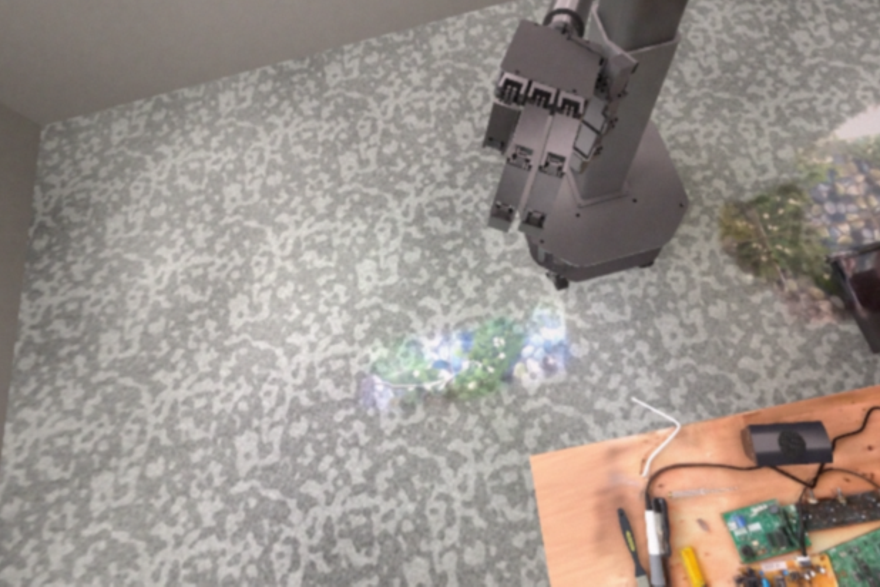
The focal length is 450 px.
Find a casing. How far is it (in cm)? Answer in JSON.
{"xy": [776, 438], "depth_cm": 82.0}
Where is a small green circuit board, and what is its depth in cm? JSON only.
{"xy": [781, 533], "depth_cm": 81.7}
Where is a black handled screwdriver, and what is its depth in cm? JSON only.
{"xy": [658, 510], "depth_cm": 83.2}
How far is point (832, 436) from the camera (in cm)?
87.2
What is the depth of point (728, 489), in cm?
84.8
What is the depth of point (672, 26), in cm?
83.3
